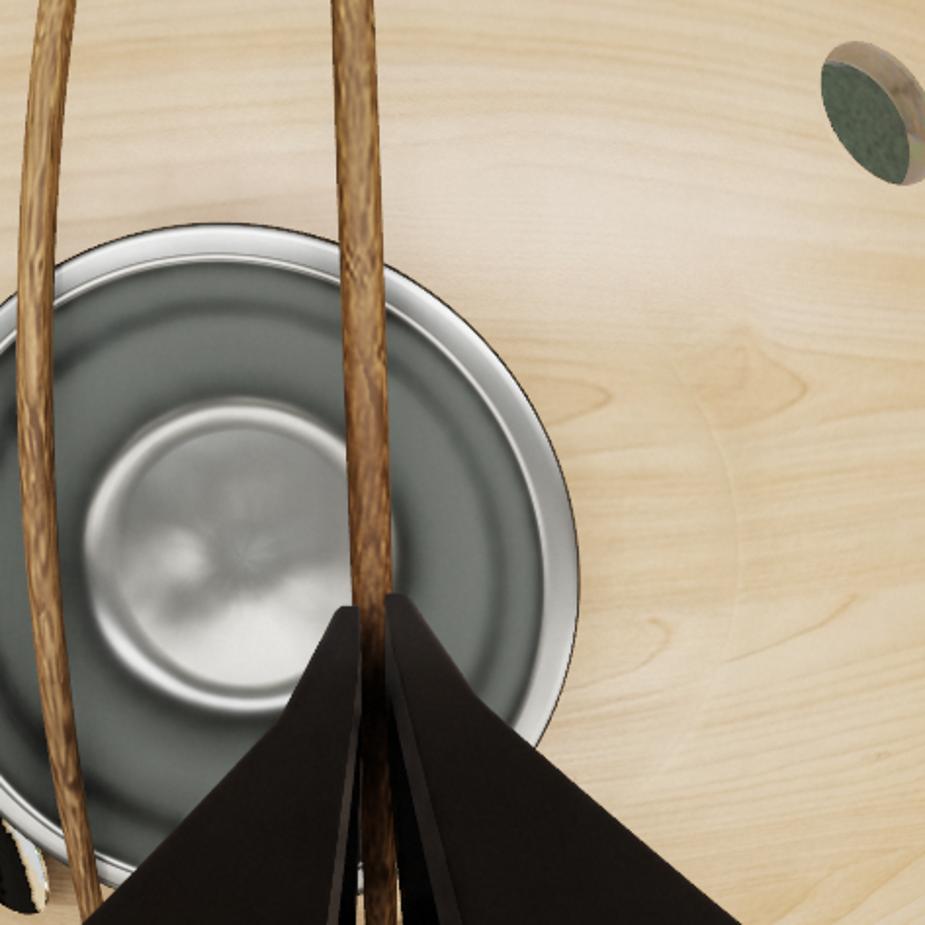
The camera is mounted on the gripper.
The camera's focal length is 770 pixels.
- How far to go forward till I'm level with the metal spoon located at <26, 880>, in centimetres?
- Approximately 0.9 centimetres
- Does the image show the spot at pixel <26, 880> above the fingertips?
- No
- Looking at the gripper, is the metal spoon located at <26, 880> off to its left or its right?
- Left
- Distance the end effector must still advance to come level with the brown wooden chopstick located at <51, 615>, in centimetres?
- Approximately 1.4 centimetres
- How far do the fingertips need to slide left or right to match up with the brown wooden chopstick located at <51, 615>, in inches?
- 2.3 inches to the left
